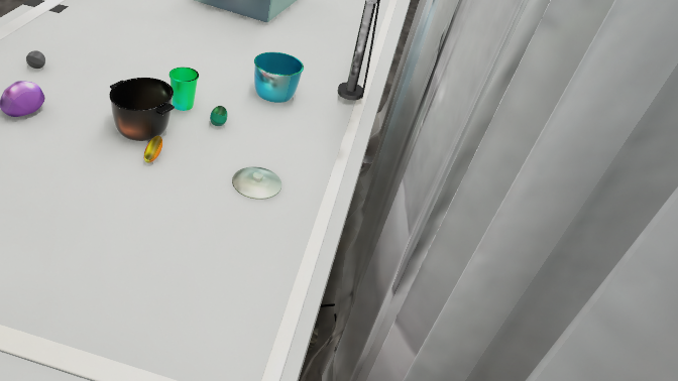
the black pot seen at (139, 121) camera depth (millimeters): 1084
the purple toy seen at (28, 93) distance from lens (millimeters): 1086
the green cup seen at (183, 77) z distance from camera (millimeters): 1231
the blue container seen at (279, 84) distance from lens (millimeters): 1287
the spot at pixel (598, 86) depth from viewpoint (millimeters): 522
farther target (the spot at pixel (322, 134), the pale green lid seen at (258, 177)): spot at pixel (322, 134)
